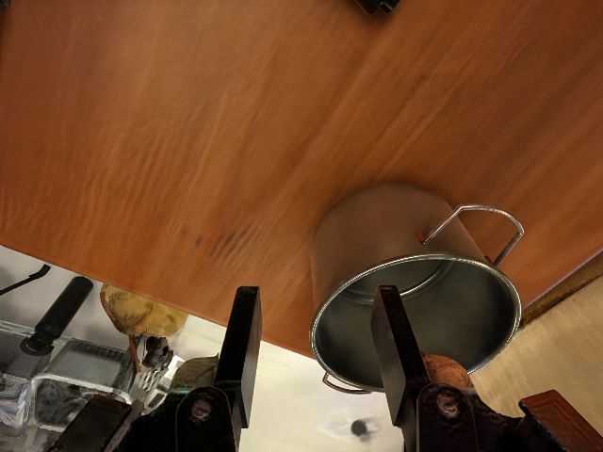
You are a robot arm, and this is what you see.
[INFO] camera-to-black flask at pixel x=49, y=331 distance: 43.3 inches
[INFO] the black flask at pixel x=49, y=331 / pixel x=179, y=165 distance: 47.7 inches
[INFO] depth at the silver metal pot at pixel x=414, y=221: 6.4 inches
